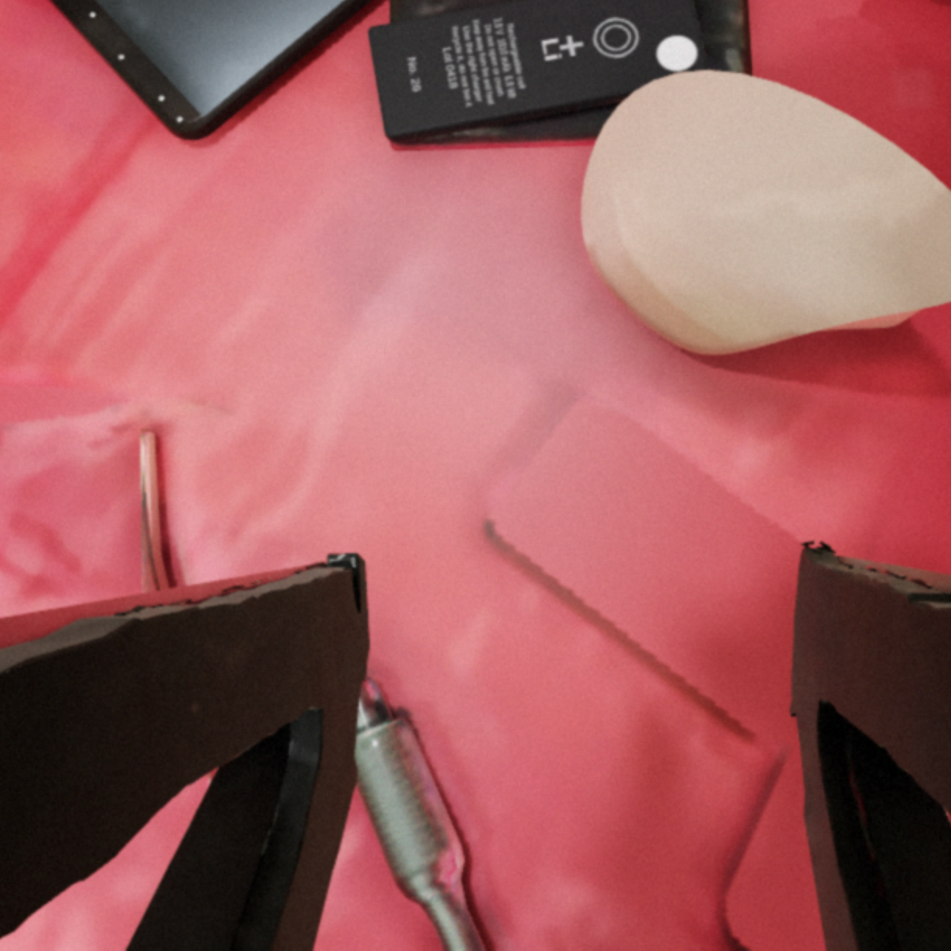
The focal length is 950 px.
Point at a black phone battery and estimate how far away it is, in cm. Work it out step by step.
Location: (653, 20)
Edges: (373, 66), (694, 6)
Span in the image = sqrt((694 - 373)^2 + (66 - 6)^2) = 327 px
Real span ≈ 8.8 cm
Depth = focal length * real span / span in the image = 950 * 8.8 / 327 = 25.6 cm
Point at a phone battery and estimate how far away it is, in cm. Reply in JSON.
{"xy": [530, 135], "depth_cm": 25.9}
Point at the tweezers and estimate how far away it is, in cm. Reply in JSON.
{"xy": [149, 572], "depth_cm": 23.6}
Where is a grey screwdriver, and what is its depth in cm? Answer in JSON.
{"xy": [386, 779], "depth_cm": 22.0}
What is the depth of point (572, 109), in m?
0.26
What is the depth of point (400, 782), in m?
0.22
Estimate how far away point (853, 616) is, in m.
0.06
